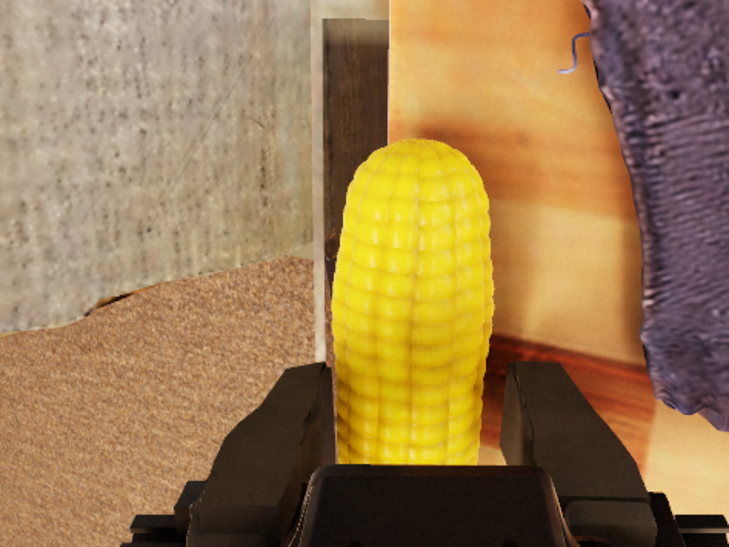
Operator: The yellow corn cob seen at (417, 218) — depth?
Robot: Around 0.132 metres
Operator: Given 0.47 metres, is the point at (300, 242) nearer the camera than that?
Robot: Yes
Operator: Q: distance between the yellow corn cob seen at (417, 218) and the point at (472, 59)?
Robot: Around 0.039 metres
